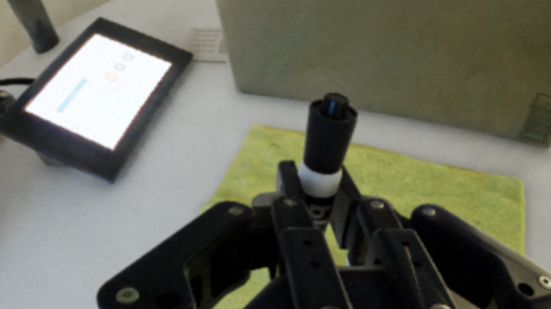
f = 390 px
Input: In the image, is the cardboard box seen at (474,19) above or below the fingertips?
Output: Above
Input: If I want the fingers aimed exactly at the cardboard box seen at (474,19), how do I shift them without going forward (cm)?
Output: Right 22.4cm, up 8.7cm
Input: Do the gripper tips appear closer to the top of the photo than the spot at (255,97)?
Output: No
